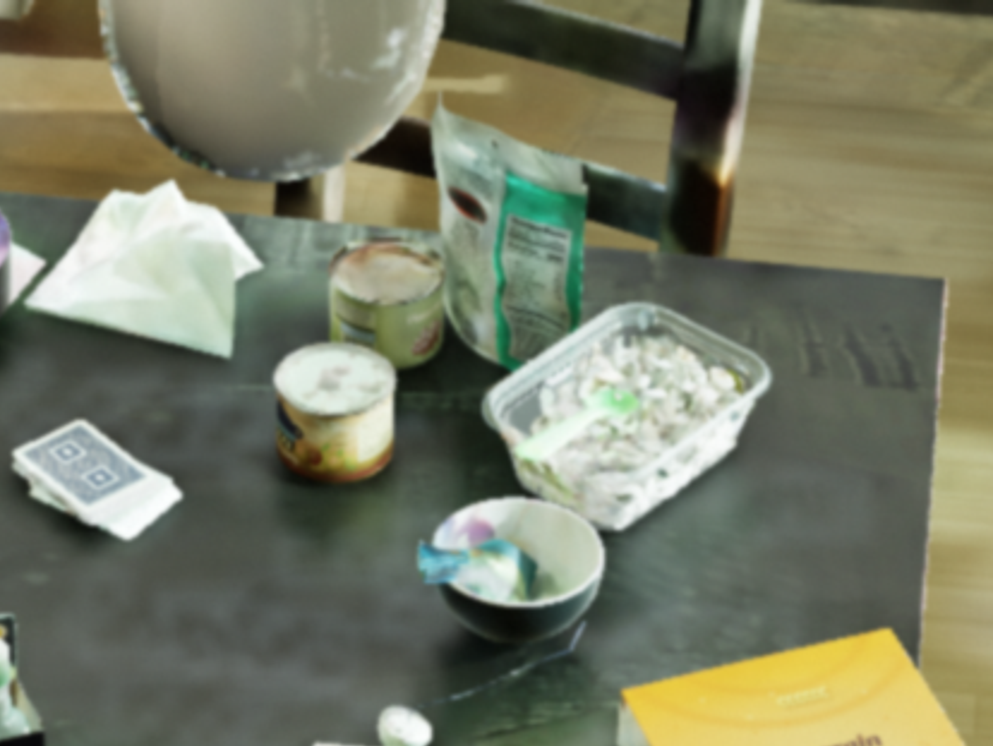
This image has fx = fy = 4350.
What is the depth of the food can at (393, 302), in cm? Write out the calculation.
Real size: about 8.1 cm
Edges: (331, 302), (443, 302)
Apparent size = 443 - 331 = 112 px
Depth = focal length * real size / apparent size = 4350 * 8.1 / 112 = 314.6 cm
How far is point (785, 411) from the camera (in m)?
3.139
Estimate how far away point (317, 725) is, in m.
2.876
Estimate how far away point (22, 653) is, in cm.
293.4
